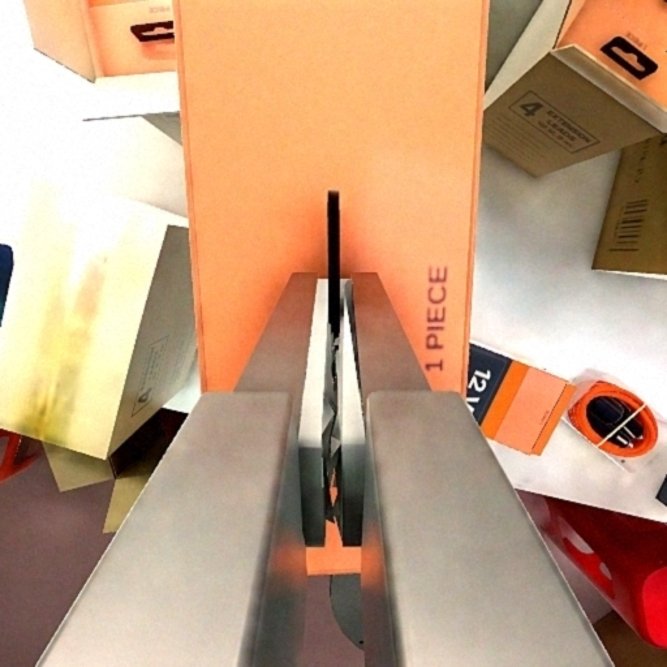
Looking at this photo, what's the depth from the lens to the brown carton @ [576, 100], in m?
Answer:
Approximately 0.333 m.
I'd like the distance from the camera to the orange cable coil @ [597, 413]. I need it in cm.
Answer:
Approximately 54.0 cm.
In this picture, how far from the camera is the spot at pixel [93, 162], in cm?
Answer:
Approximately 49.3 cm.
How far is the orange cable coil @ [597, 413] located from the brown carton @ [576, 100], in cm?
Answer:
Approximately 40.3 cm.
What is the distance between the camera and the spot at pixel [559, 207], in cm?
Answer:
Approximately 51.2 cm.
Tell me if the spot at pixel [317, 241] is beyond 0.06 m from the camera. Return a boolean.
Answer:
True
